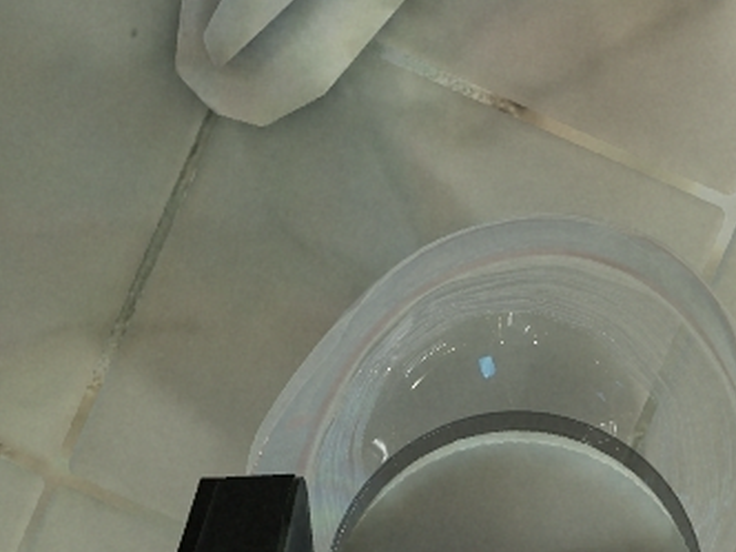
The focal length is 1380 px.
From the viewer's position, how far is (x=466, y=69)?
0.301m

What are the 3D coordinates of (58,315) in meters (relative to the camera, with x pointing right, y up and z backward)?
(-0.066, -0.009, -0.305)

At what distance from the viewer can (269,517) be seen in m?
0.093

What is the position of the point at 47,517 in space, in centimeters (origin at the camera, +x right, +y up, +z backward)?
(-6.9, -5.2, -30.2)

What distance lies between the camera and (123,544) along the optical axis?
30.0 centimetres

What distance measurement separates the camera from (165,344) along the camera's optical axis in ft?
0.992

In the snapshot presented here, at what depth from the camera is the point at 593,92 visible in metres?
0.297

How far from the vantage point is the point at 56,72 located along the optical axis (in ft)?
1.014

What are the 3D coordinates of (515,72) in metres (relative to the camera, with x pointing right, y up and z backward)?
(0.032, 0.044, -0.299)

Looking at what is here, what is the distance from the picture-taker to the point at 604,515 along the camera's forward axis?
3.70 inches

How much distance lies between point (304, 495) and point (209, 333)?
0.205 meters

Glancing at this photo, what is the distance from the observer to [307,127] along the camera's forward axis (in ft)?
0.994

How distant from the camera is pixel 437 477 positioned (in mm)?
95
